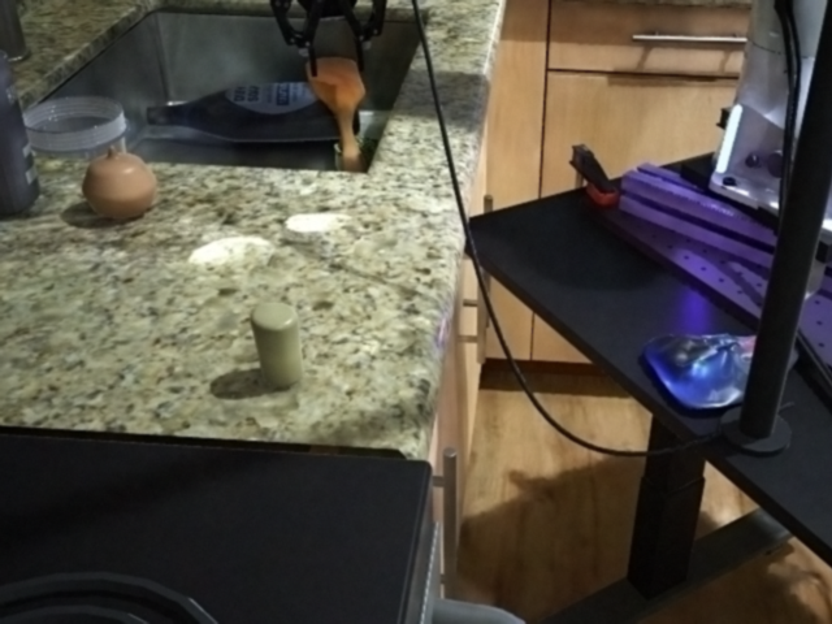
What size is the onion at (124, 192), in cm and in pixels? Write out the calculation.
True size ≈ 5.5 cm
Edges: (96, 158), (141, 213)
Apparent size = √((141 − 96)² + (213 − 158)²) = 71 px
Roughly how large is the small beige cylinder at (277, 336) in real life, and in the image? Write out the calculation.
True size ≈ 5.4 cm
Edges: (270, 303), (289, 385)
Apparent size = √((289 − 270)² + (385 − 303)²) = 84 px
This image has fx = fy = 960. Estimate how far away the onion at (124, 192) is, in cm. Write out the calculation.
Depth = focal length × true size / apparent size = 960 × 5.5 / 71 = 74.4 cm
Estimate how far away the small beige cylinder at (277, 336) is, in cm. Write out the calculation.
Depth = focal length × true size / apparent size = 960 × 5.4 / 84 = 61.7 cm
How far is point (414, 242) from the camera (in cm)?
77.8
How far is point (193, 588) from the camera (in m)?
0.466
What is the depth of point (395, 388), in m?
0.619
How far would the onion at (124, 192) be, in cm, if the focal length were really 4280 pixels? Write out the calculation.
Depth = focal length × true size / apparent size = 4280 × 5.5 / 71 = 331.5 cm
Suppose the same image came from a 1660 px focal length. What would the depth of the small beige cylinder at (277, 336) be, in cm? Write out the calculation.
Depth = focal length × true size / apparent size = 1660 × 5.4 / 84 = 106.7 cm
